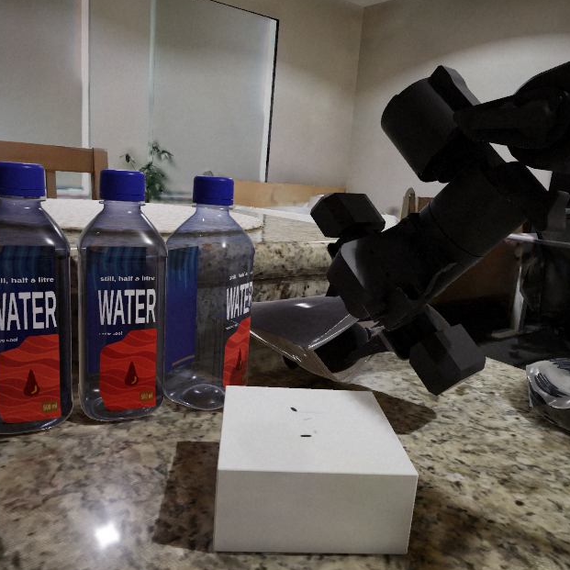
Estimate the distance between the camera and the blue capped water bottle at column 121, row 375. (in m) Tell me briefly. Roughly 0.368m.
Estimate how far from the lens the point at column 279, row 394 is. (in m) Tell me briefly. 0.336m from the camera.
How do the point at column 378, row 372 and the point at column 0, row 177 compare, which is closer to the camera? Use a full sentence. It looks like the point at column 0, row 177 is nearer.
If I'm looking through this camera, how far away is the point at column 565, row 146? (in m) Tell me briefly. About 0.300m from the camera.
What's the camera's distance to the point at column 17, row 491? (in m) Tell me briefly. The point at column 17, row 491 sits about 0.293m away.
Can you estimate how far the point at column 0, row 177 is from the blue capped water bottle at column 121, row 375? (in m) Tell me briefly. Estimated: 0.152m.
